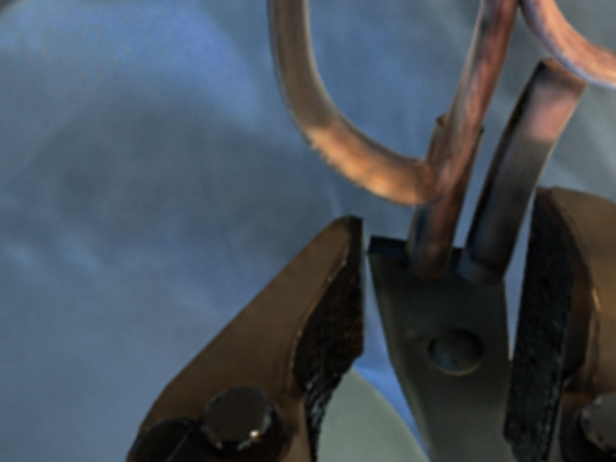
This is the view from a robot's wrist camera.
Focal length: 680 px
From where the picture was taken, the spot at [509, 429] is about 0.128 metres away.
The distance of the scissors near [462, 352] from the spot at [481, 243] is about 0.026 metres.
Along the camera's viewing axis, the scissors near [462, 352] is 0.133 metres out.
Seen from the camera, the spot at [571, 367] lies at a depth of 0.081 metres.
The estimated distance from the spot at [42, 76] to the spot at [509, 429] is 0.134 metres.
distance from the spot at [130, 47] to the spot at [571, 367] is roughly 0.127 metres
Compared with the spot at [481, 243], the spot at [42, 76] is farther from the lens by 0.059 metres.
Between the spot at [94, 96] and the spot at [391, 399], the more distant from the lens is the spot at [391, 399].
